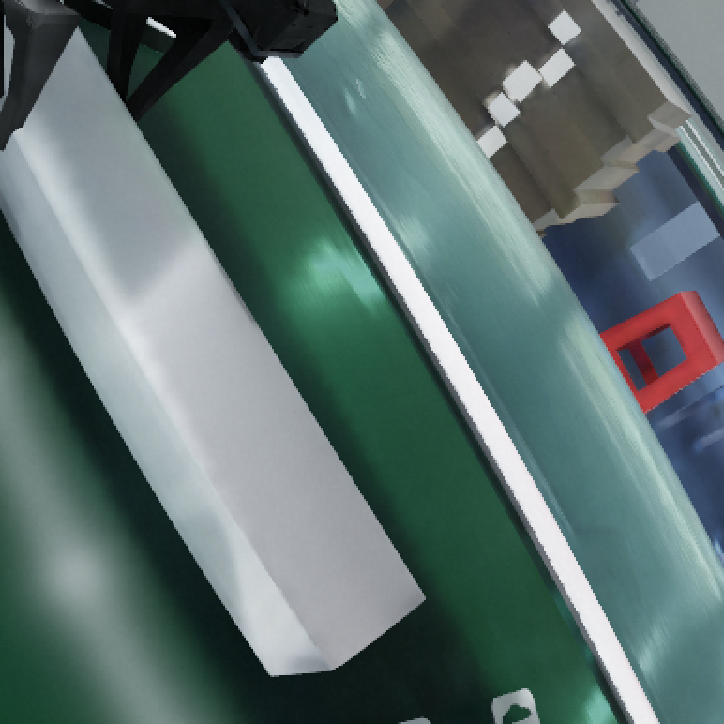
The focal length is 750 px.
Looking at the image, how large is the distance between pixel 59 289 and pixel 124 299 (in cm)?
3.5

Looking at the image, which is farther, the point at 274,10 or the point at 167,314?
the point at 167,314

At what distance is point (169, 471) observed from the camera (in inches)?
10.69

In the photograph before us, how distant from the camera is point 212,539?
27.0 cm

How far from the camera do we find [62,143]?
0.280 meters

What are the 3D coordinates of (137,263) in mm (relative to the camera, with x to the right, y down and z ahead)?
(-87, -38, 280)

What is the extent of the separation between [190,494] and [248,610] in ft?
0.165

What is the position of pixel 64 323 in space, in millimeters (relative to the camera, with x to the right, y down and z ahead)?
(-120, -15, 284)

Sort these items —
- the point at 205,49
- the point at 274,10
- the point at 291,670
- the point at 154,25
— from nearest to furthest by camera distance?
the point at 274,10 < the point at 291,670 < the point at 205,49 < the point at 154,25

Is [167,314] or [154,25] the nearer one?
[167,314]

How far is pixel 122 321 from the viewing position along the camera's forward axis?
263mm

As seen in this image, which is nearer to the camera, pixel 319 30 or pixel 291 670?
pixel 319 30

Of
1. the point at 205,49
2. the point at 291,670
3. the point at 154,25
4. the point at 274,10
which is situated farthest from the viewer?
the point at 154,25

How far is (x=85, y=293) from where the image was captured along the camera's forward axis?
10.57 inches

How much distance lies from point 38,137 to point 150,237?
0.206 ft

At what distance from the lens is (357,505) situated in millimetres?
305

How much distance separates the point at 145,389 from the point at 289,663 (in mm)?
117

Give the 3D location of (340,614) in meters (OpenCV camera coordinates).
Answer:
(-0.007, 0.095, 0.271)

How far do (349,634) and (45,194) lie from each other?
20.5cm

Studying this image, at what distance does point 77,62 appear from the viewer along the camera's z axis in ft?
1.012

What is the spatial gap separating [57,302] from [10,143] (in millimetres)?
69

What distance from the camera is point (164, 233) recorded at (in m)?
0.298

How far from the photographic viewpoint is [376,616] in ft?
0.928
